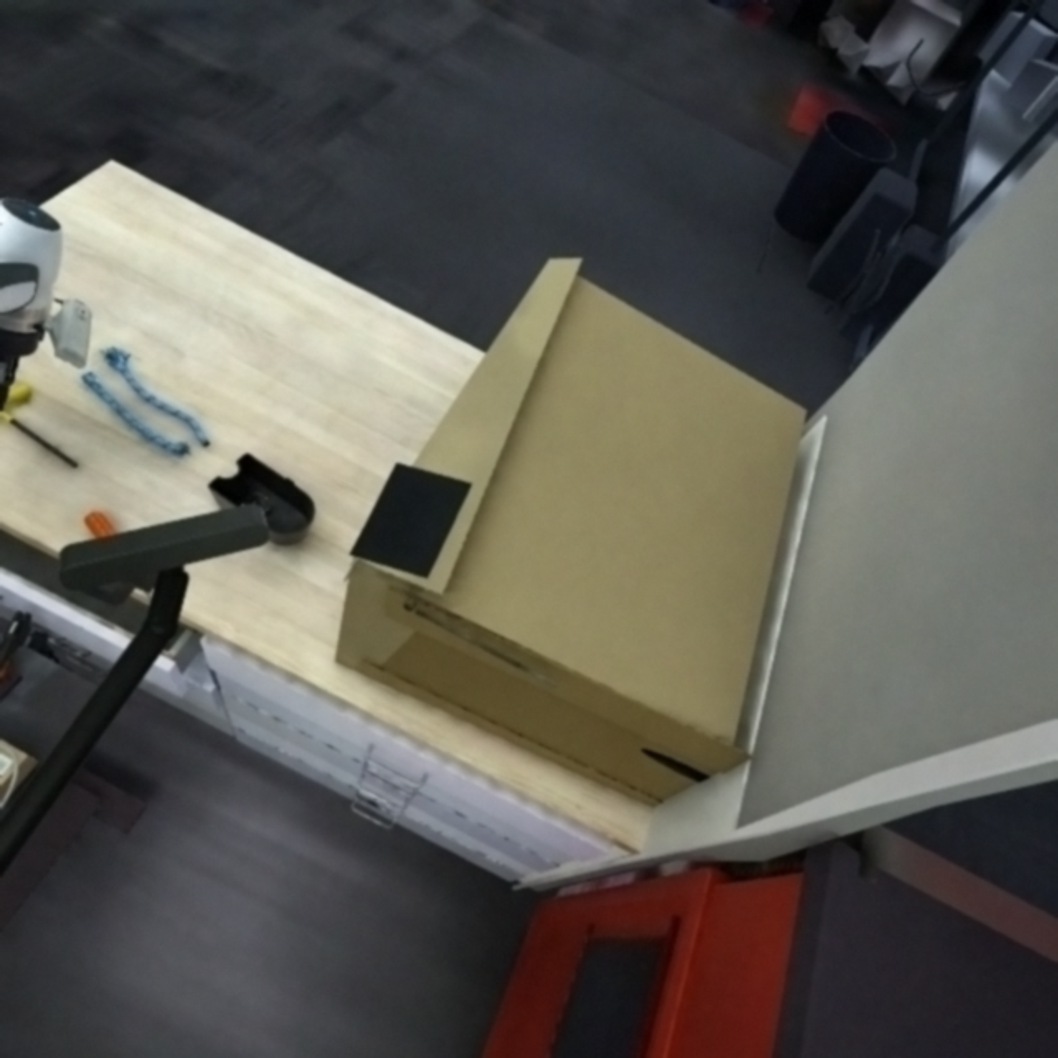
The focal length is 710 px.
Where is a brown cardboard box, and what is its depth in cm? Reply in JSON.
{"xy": [610, 496], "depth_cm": 107.9}
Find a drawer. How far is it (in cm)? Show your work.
Location: (262, 744)
Edges: (236, 739), (512, 880)
Span in the image = √((512 − 236)² + (880 − 739)²) = 310 px
Actual span ≈ 75.6 cm
Depth = focal length × actual span ÷ span in the image = 710 × 75.6 ÷ 310 = 173.1 cm
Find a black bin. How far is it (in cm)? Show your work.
Location: (298, 509)
Edges: (231, 476), (310, 531)
Span in the image = √((310 − 231)² + (531 − 476)²) = 96 px
Actual span ≈ 16.2 cm
Depth = focal length × actual span ÷ span in the image = 710 × 16.2 ÷ 96 = 119.8 cm
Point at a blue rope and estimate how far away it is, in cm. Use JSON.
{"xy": [124, 372], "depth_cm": 130.8}
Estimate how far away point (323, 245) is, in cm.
282.2
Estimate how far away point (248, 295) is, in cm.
149.3
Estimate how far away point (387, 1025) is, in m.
1.640
